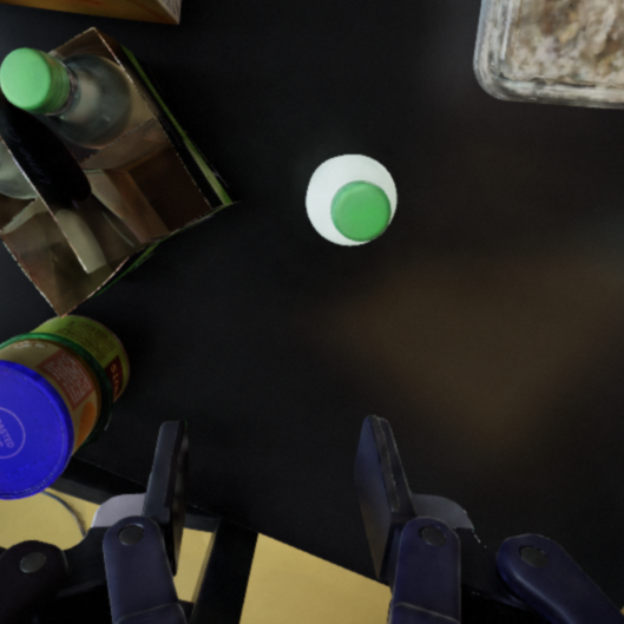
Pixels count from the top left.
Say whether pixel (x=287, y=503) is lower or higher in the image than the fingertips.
Pixel (x=287, y=503) is lower in the image.
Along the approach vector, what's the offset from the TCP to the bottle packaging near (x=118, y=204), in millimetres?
Something like 210 mm.
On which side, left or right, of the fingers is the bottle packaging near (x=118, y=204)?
Hmm, left.
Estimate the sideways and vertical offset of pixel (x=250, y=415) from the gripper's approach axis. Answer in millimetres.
Move 1 mm to the left and 173 mm down.
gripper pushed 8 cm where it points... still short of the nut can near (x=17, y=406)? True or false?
true
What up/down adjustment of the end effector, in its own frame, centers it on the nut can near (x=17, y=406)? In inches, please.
It's 3.7 in down in the gripper's frame.
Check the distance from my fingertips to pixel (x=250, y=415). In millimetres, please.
Roughly 297 mm.
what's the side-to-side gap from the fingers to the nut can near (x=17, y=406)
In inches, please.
Maybe 5.5 in to the left.
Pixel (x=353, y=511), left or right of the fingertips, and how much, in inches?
Best guess: 3.3 in to the right.
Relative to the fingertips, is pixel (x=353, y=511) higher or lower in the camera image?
Pixel (x=353, y=511) is lower in the camera image.
